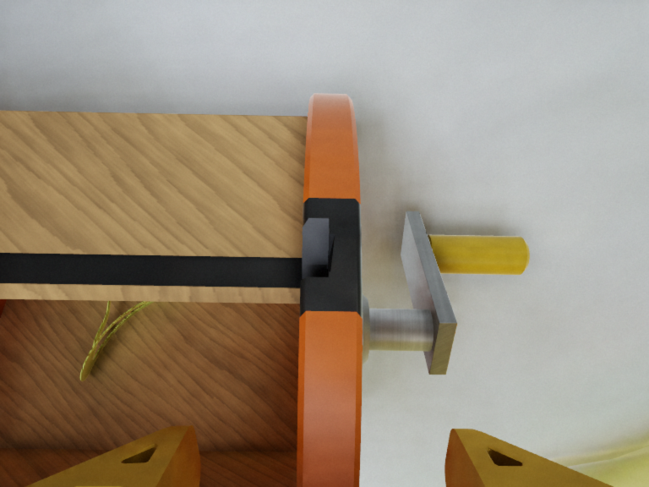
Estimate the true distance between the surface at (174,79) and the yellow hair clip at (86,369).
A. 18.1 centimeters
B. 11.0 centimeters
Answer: B
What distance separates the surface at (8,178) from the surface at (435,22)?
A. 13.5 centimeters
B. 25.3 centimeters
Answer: A
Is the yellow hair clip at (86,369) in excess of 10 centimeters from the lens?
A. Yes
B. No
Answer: A
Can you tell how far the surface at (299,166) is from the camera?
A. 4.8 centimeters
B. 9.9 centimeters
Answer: B
